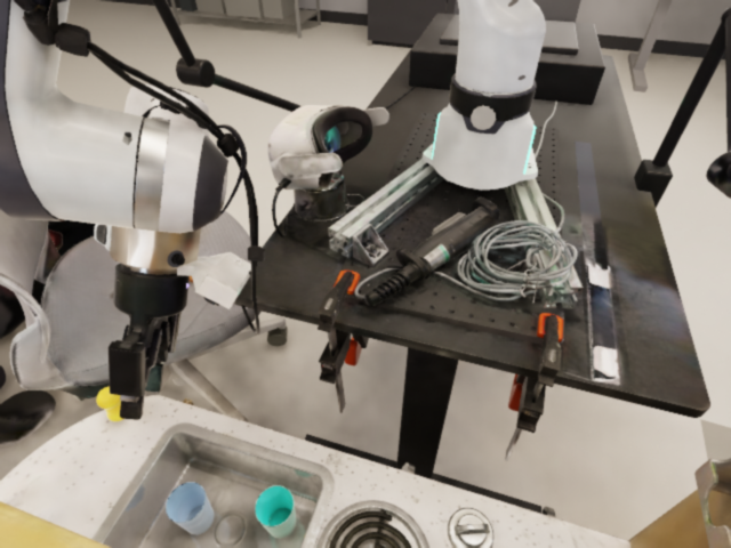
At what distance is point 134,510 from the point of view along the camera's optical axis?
56.2cm

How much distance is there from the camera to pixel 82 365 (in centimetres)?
84.2

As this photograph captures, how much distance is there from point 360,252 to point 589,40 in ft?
3.150

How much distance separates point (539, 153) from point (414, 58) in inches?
17.39

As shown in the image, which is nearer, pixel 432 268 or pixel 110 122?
pixel 110 122

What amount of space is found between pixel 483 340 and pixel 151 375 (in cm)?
41.4

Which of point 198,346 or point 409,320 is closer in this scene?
point 409,320

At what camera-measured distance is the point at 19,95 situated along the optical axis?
0.979ft

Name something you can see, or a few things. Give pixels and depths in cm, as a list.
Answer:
- blue cup [195, 504]: 60.5 cm
- stove knob [470, 523]: 52.3 cm
- turquoise cup [278, 499]: 59.0 cm

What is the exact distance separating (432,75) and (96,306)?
37.30 inches

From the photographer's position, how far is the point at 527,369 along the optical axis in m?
0.521

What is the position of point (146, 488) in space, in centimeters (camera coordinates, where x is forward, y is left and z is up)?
(57.9, 28.6, -28.0)

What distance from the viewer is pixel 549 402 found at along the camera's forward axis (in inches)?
49.75

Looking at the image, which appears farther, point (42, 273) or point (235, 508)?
point (42, 273)

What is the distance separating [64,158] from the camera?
0.320 m

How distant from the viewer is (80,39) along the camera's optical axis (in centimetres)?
28.7

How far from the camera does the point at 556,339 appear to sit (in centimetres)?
49.6

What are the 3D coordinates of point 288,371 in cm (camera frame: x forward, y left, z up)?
(134.7, 23.4, -29.7)
